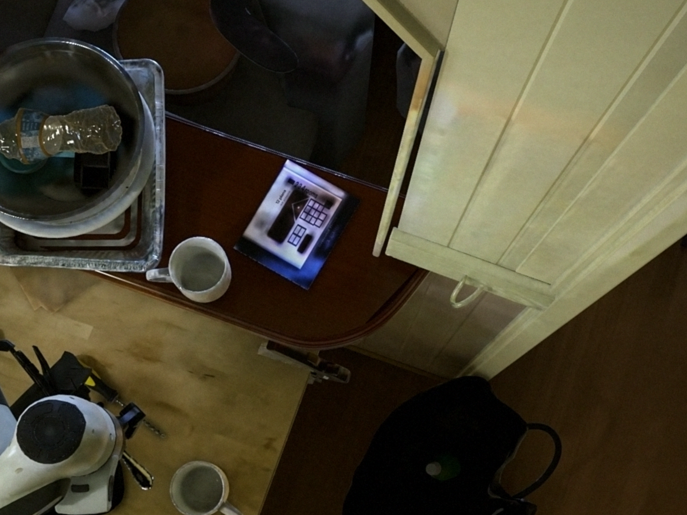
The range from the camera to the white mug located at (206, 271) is 1.63 m.
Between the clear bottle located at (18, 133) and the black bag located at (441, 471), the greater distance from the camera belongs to the black bag.
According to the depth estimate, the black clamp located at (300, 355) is 1.68 m from the camera.
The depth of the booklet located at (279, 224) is 1.65 m.
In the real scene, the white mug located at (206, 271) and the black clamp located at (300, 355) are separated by 0.20 m, point to point.
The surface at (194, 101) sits 2.29 m from the camera.
